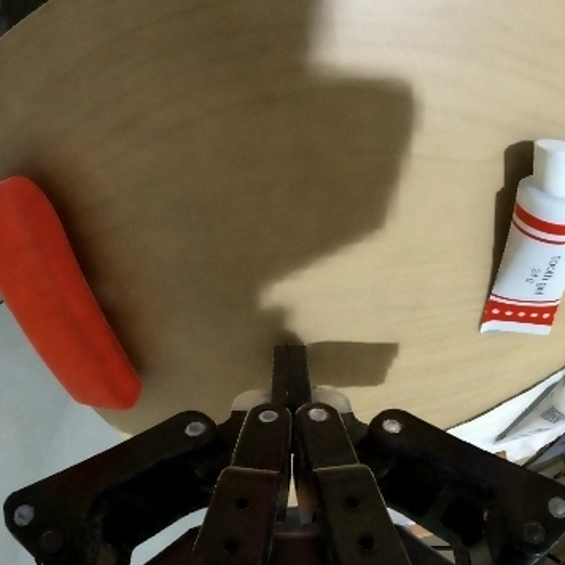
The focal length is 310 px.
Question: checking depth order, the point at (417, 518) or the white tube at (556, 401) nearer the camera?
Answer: the point at (417, 518)

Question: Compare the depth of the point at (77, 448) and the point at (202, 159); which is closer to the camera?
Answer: the point at (202, 159)

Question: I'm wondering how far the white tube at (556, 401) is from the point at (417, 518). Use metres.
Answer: about 0.173 metres

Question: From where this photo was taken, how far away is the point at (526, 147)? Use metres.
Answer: about 0.068 metres

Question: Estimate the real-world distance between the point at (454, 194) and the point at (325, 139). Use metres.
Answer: about 0.043 metres

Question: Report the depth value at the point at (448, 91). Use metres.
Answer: about 0.062 metres

